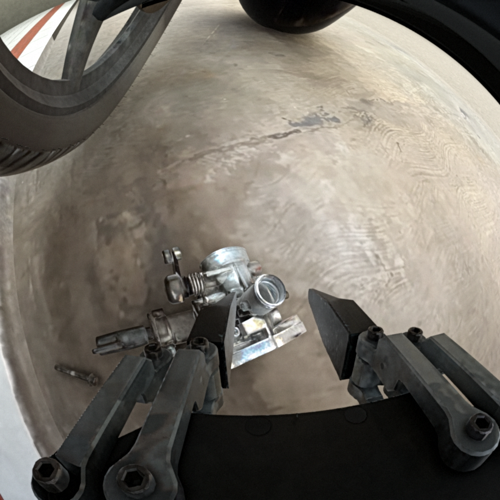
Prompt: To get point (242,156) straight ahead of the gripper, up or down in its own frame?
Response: up

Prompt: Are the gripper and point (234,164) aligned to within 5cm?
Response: no

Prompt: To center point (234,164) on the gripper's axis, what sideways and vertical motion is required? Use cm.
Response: left 3.1 / up 9.2

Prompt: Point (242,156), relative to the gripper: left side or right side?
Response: left

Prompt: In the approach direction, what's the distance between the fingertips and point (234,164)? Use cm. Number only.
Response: 16.4

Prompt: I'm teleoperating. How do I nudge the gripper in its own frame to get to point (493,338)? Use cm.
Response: right 36.7 / down 13.1 / forward 7.1

